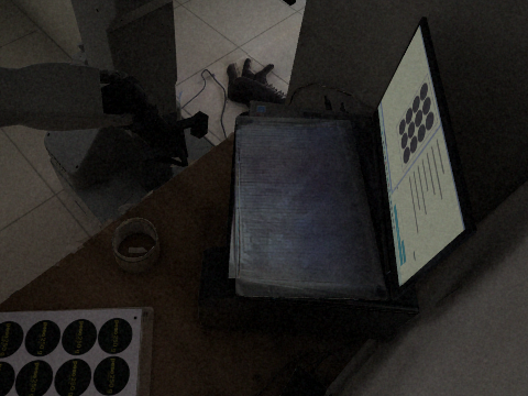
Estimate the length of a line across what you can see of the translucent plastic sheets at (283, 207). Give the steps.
True span ≈ 22.5 cm
Endpoints: (235, 207), (369, 207)
Span in the image = 369 - 235 = 134 px
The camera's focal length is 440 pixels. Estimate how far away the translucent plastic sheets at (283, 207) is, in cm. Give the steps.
Distance from the camera = focal length × true span / span in the image = 440 × 22.5 / 134 = 73.9 cm
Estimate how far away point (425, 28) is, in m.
0.662
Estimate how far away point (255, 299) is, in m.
0.675
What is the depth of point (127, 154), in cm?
149.8
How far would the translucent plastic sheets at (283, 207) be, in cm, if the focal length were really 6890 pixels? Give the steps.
Distance from the camera = focal length × true span / span in the image = 6890 × 22.5 / 134 = 1156.9 cm
